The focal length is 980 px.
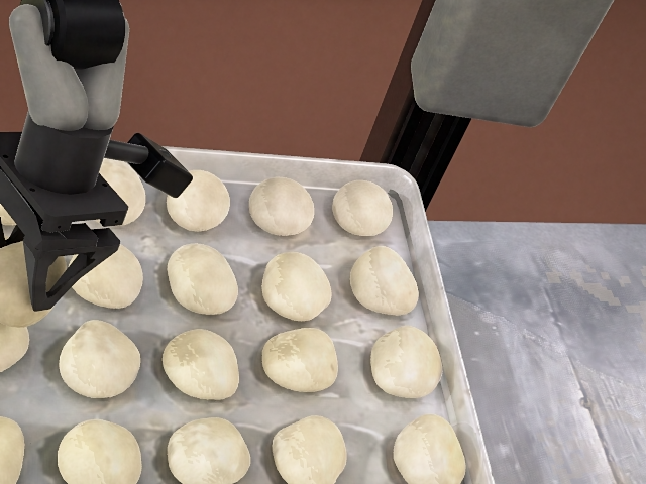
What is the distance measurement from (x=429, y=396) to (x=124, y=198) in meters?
0.331

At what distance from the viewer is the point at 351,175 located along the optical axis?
1.017m

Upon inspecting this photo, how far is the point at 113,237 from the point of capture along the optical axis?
701 millimetres

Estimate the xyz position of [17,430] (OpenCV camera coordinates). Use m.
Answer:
(-0.232, 0.143, 0.747)

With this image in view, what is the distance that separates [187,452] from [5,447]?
135mm

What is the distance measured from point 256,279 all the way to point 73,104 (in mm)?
326

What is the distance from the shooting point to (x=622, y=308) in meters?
1.054

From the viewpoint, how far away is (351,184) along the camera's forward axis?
98.4 centimetres

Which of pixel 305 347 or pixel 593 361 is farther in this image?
pixel 593 361

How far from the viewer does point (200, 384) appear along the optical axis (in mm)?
811

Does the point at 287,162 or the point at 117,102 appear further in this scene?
the point at 287,162

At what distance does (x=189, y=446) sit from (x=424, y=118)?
72.5cm

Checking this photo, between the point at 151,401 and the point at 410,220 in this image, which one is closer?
the point at 151,401

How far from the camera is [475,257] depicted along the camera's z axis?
3.439 ft

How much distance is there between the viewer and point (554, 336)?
39.64 inches

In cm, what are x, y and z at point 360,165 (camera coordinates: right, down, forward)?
(3.9, -7.9, 101.3)

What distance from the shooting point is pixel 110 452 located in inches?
28.99

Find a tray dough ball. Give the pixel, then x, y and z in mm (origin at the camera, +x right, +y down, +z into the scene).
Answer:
(270, 199), at (-51, -41, 938)
